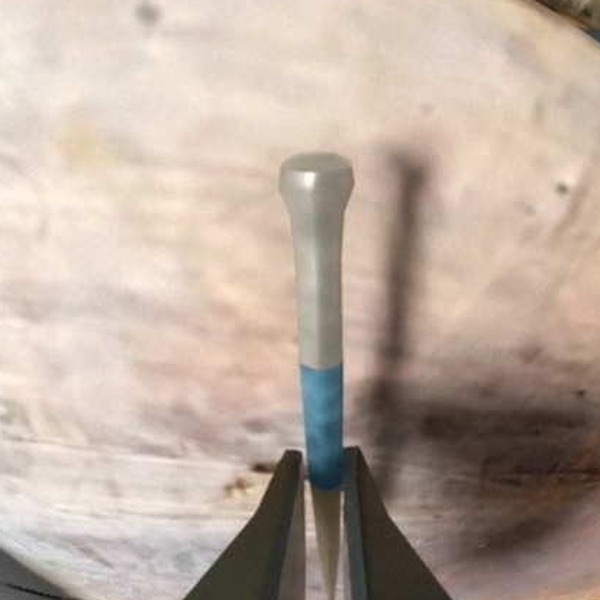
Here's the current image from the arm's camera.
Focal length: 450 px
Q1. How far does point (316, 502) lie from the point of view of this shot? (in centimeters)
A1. 11.3

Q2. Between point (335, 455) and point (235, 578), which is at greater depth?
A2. point (335, 455)

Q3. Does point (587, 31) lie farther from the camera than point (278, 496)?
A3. Yes.

